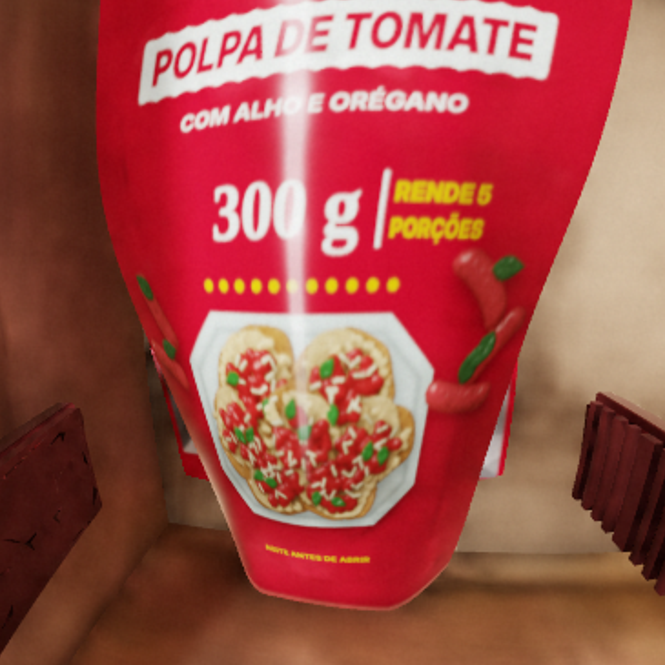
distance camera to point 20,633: 69 mm
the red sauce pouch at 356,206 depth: 73 mm
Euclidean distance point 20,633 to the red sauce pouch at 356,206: 114 mm
